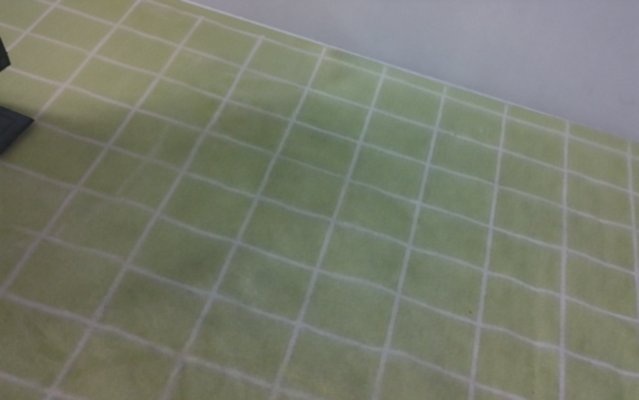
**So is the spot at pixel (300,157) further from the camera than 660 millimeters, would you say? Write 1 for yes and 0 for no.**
0

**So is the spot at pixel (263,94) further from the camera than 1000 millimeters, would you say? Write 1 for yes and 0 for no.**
0

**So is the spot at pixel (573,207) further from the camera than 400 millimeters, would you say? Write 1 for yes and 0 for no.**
1

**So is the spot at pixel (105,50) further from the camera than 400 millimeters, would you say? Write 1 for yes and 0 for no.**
1

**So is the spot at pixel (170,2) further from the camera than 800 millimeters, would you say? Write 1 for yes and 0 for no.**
0

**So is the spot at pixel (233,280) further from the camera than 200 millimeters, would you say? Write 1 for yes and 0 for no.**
1

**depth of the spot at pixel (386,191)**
I'd estimate 475 millimeters.

